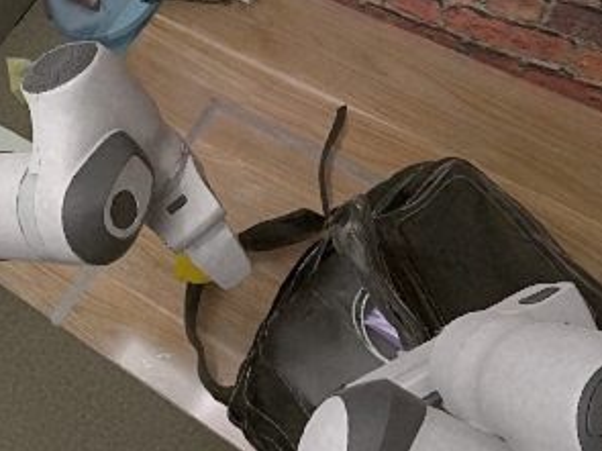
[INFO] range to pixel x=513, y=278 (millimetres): 757
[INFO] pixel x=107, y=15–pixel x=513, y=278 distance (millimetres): 1441
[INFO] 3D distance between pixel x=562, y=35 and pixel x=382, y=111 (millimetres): 274
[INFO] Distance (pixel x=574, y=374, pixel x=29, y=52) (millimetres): 2446
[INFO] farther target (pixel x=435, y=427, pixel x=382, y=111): pixel x=382, y=111
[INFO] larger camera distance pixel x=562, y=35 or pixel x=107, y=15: pixel x=107, y=15
